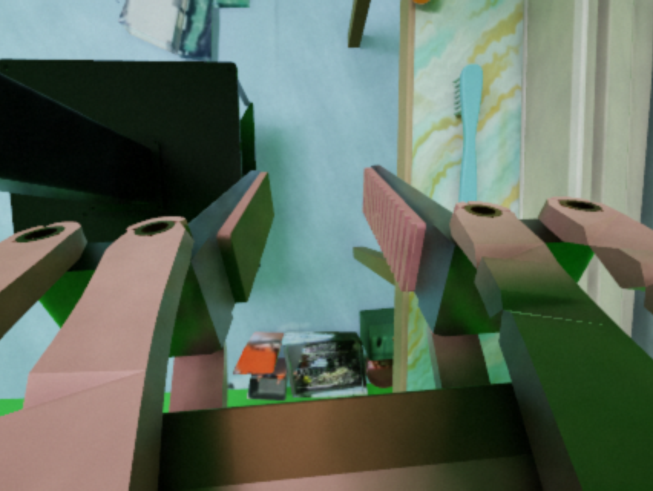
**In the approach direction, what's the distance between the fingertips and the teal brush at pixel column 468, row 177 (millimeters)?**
Roughly 82 millimeters.

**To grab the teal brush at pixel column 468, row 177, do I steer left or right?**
Right.

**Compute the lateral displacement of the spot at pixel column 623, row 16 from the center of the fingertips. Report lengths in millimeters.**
Right 200 millimeters.

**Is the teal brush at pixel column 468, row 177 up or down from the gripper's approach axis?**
Down.

